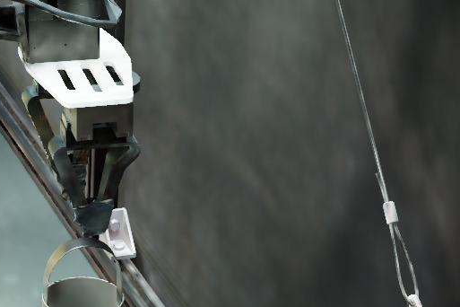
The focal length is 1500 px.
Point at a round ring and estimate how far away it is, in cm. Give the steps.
Location: (108, 305)
Edge pixels: (43, 280), (121, 280)
Span in pixels = 121 - 43 = 78 px
True span ~ 5.4 cm
Distance from the camera = focal length * true span / span in pixels = 1500 * 5.4 / 78 = 103.8 cm
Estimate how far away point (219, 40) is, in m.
0.913
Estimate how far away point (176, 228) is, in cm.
101.9
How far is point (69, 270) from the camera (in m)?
1.121
